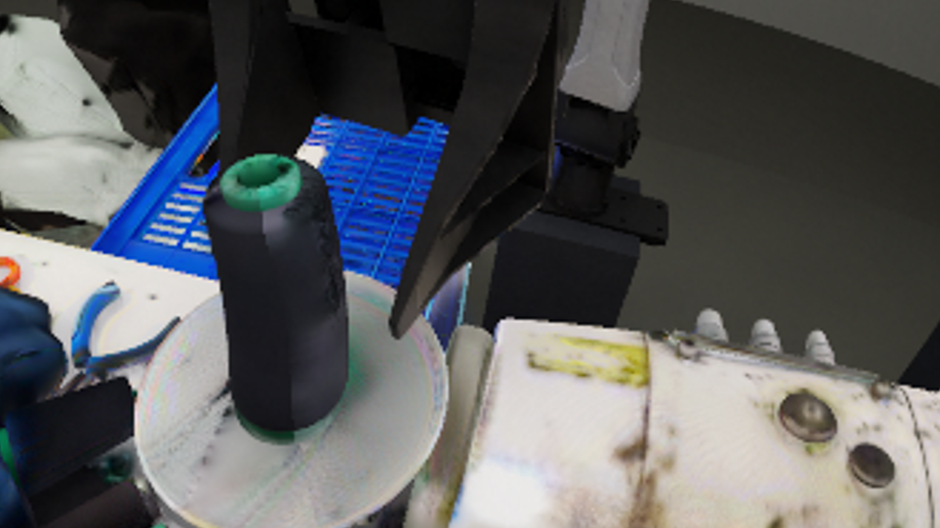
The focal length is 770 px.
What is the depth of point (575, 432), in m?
0.295
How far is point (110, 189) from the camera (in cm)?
179.6
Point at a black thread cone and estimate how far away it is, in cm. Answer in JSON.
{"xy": [281, 261], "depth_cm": 22.6}
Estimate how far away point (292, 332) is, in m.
0.248
